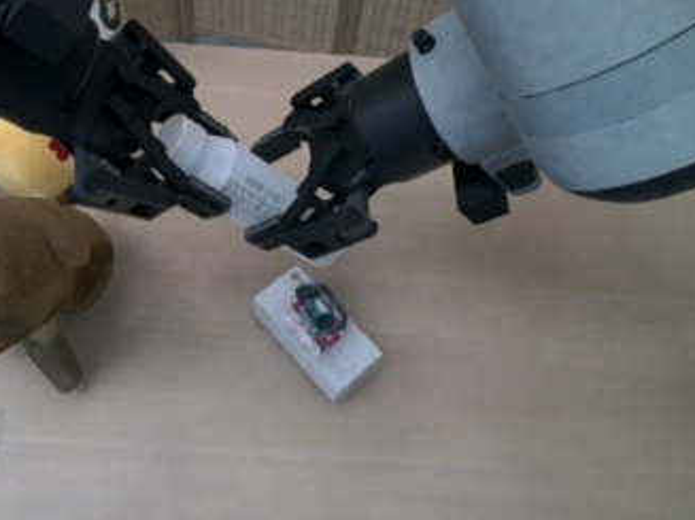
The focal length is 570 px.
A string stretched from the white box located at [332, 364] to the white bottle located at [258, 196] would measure 22 cm.
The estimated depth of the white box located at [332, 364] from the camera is 55 cm.
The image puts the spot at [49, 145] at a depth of 60 cm.
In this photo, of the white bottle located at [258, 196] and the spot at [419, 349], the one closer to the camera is the white bottle located at [258, 196].
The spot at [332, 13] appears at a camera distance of 166 cm.
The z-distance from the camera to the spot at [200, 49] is 79 cm.
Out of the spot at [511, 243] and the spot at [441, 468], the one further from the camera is the spot at [511, 243].
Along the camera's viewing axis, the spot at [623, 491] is 58 cm out.
